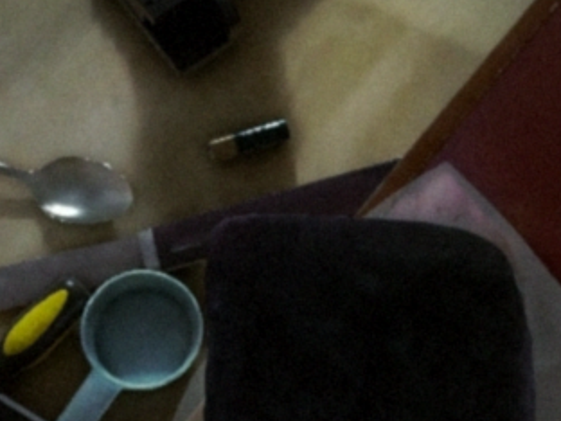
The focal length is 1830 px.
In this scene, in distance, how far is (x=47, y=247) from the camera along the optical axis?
1105 mm

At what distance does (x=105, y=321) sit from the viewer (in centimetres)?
108.6

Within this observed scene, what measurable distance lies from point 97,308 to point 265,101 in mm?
167

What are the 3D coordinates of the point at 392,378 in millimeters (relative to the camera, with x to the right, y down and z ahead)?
(56, 84, 916)

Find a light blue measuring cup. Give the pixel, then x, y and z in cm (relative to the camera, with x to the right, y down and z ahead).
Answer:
[151,313], at (-7.6, 6.1, 108.8)

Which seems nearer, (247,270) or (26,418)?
(247,270)

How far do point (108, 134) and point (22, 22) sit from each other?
0.090m

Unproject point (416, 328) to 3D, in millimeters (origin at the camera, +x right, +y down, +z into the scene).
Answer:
(69, 60, 924)

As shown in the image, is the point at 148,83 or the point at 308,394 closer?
the point at 308,394

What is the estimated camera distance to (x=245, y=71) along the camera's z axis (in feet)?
3.726

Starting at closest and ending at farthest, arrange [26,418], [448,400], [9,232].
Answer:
1. [448,400]
2. [26,418]
3. [9,232]

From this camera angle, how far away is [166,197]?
1115 millimetres

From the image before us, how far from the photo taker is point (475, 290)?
928 millimetres

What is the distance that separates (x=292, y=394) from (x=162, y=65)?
0.970 ft

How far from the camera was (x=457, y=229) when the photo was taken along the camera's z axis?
37.20 inches

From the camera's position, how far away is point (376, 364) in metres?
0.919

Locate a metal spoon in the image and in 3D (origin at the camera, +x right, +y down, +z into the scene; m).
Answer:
(56,195), at (-0.136, -0.009, 1.111)

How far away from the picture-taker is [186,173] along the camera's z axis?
1.119m

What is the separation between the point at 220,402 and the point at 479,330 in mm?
135
